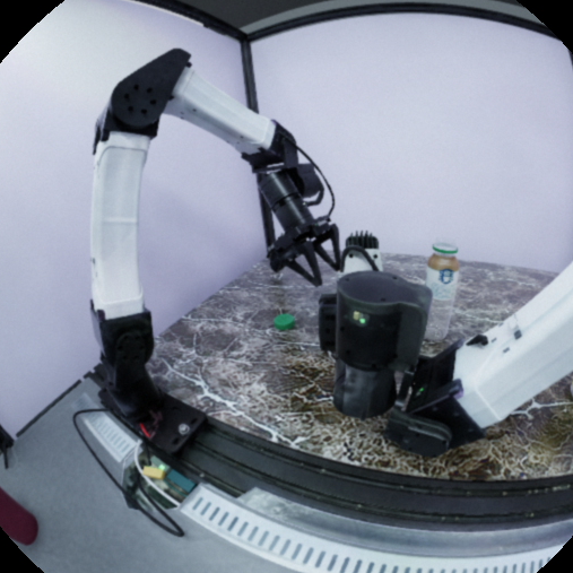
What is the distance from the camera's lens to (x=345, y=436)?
250 millimetres

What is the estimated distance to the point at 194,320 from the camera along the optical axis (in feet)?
1.770

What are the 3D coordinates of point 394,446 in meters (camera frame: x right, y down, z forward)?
(0.119, 0.175, 0.224)

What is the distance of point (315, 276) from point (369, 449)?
27.0cm

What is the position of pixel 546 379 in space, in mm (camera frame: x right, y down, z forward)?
(170, 59, 96)

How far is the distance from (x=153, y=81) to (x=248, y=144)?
0.588 ft

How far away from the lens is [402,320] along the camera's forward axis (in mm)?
156

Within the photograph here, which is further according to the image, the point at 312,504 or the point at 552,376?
the point at 312,504

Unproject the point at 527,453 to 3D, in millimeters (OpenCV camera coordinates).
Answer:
(275, 188, 151)

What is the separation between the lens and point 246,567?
4.71 inches

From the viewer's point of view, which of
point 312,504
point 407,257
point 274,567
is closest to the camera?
point 274,567

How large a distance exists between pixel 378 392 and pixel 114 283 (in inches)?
10.72

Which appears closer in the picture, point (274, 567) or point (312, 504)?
point (274, 567)

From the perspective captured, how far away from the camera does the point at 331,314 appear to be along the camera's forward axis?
289 millimetres

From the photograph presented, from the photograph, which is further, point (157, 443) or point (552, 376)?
point (157, 443)

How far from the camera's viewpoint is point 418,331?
0.151 meters

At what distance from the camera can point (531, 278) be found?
511 mm

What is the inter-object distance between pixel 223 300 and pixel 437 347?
483mm

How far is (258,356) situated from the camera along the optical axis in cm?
40.6

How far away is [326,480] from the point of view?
0.204m

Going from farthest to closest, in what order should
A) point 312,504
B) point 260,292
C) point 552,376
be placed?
1. point 260,292
2. point 312,504
3. point 552,376

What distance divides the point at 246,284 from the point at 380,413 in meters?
0.540

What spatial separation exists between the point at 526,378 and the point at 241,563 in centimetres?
26.6
